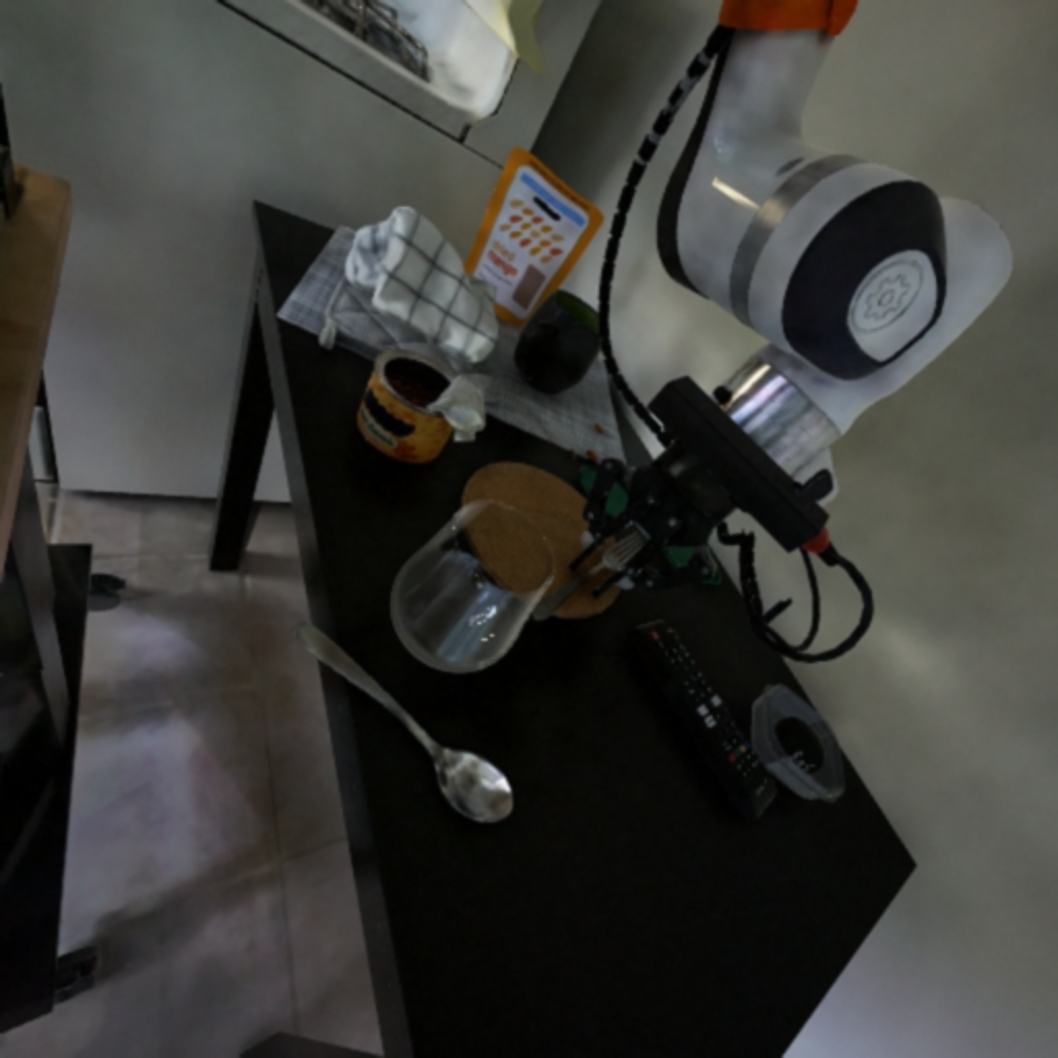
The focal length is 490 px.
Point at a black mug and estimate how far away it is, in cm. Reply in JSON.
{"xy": [540, 362], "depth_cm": 62.1}
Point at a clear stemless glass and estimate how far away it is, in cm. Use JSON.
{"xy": [439, 610], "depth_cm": 28.4}
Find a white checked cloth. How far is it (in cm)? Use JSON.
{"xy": [432, 269], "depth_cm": 56.1}
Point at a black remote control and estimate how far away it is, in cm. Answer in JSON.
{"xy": [705, 713], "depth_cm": 41.9}
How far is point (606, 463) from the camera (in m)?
0.424
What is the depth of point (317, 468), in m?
0.394
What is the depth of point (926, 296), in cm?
26.0
